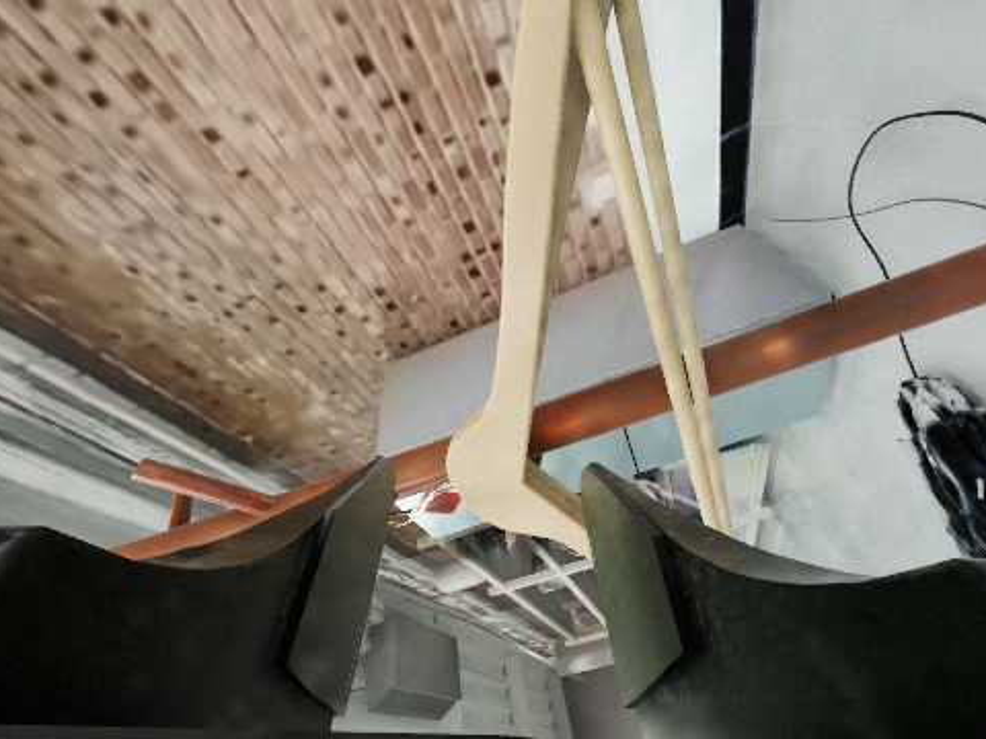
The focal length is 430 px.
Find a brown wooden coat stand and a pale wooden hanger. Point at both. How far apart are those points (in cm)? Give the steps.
Brown wooden coat stand: at (742, 352), depth ≈ 25.6 cm
Pale wooden hanger: at (491, 467), depth ≈ 25.3 cm
Gap in the image plane ≈ 16.5 cm
Depth gap = 25.6 - 25.3 = 0.3 cm
Distance = sqrt(gap in the image plane^2 + depth gap^2) = sqrt(16.5^2 + 0.3^2) = 16.5 cm
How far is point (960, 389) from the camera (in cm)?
92.8
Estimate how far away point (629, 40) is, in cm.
15.8
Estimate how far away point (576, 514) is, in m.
0.274
